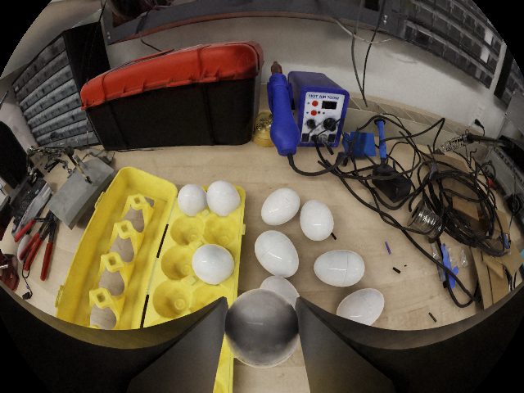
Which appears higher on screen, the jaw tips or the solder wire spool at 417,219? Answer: the solder wire spool at 417,219
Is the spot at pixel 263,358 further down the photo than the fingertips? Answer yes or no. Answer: yes
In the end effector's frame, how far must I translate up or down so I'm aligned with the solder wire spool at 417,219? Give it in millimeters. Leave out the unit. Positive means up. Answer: -37
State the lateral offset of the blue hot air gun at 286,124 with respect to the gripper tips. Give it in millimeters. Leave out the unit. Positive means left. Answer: -44
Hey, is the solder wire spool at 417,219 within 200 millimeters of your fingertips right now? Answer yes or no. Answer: no
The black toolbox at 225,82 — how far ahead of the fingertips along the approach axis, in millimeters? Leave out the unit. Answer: 304
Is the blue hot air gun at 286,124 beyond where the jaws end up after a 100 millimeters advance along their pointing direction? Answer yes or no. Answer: yes
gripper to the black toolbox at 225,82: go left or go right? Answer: left
